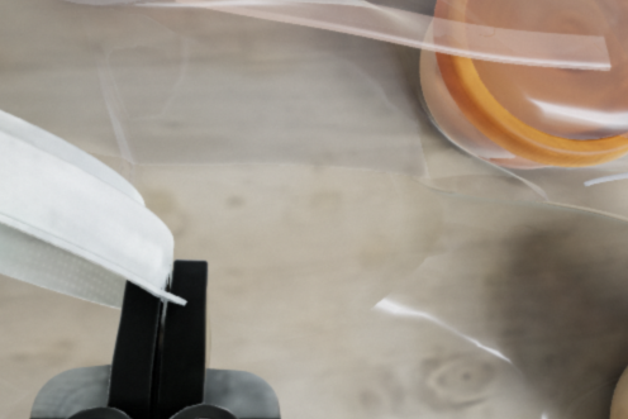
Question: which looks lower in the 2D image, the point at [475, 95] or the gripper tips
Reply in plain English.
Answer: The gripper tips are lower in the 2D image.

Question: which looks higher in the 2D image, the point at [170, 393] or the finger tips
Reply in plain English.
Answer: In the 2D image, the finger tips appear higher than the point at [170, 393].

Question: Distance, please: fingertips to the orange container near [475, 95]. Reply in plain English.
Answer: The distance from the fingertips to the orange container near [475, 95] is 5 inches.

